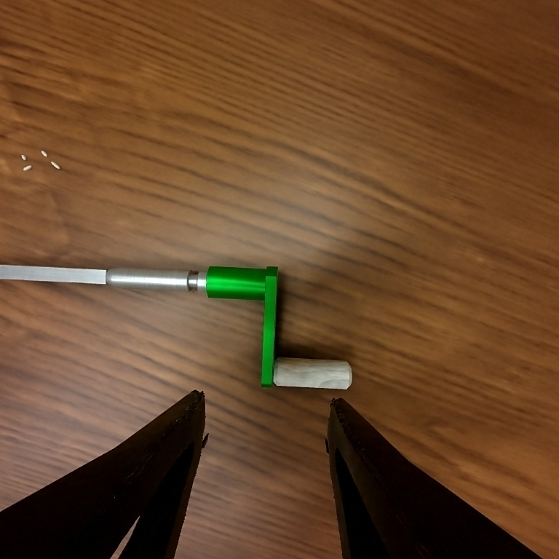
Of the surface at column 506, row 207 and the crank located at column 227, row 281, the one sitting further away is the surface at column 506, row 207.
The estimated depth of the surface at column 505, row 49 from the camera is 16.5 centimeters.
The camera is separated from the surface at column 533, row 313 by 16.6 centimeters.
